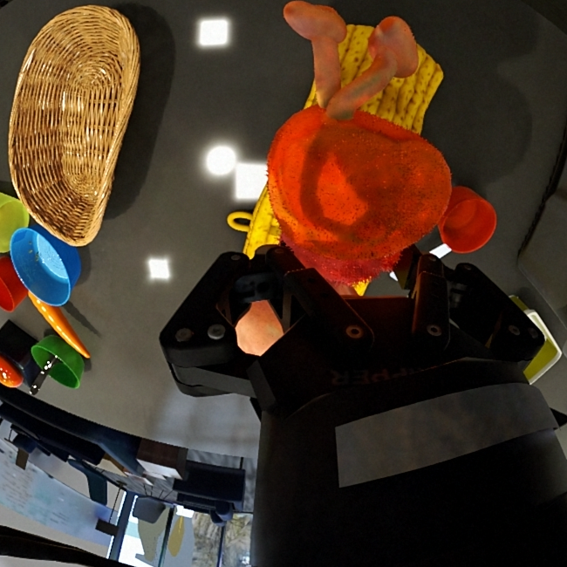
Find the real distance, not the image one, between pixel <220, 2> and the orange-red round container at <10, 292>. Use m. 0.483 m
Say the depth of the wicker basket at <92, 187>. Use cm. 24.7 cm
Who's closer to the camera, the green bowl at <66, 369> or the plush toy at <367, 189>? the plush toy
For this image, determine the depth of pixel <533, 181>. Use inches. 9.0 in
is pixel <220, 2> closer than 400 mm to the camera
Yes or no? yes
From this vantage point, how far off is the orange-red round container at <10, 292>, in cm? 29.6 cm
